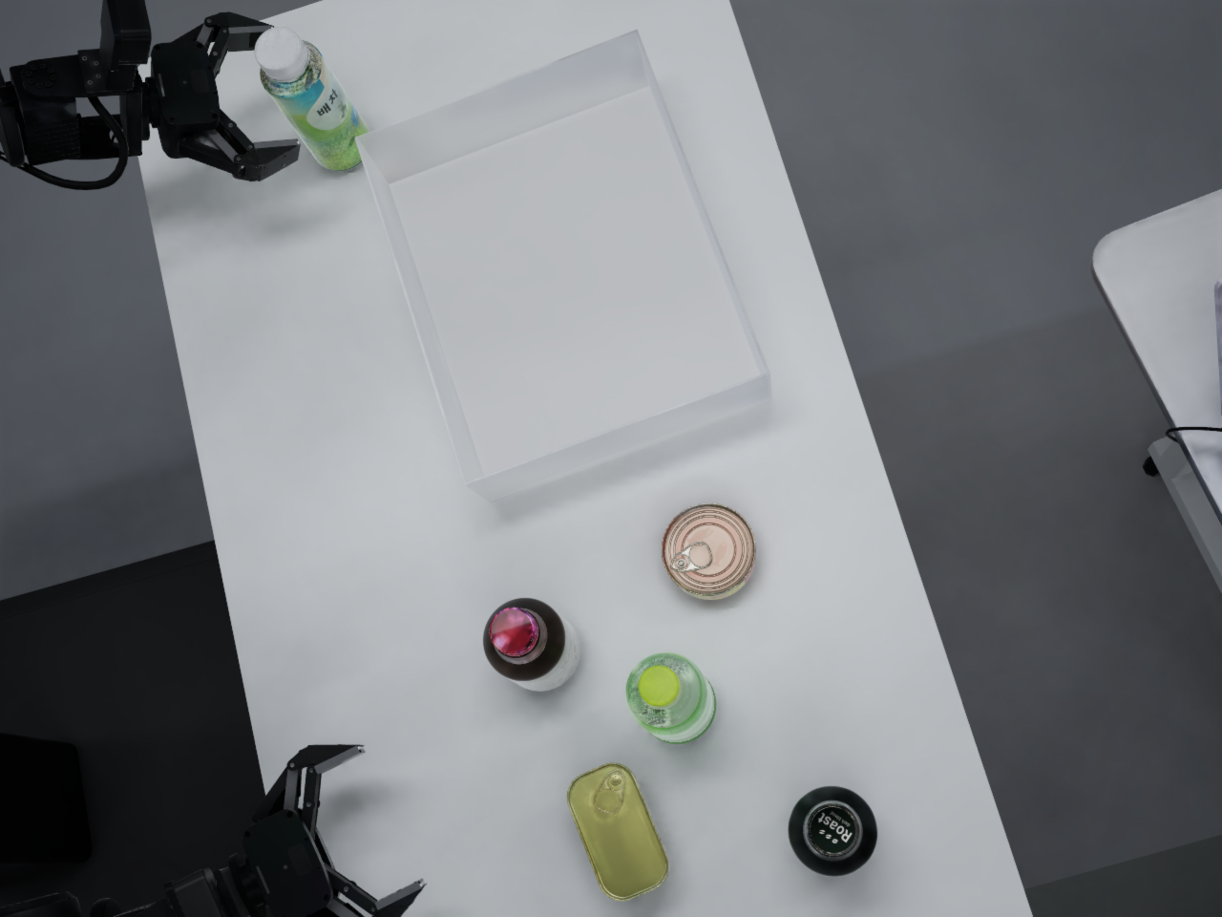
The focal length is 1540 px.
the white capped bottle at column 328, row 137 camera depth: 1.35 metres
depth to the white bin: 1.34 metres
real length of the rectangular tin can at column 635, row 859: 0.10 metres
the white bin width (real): 0.28 metres
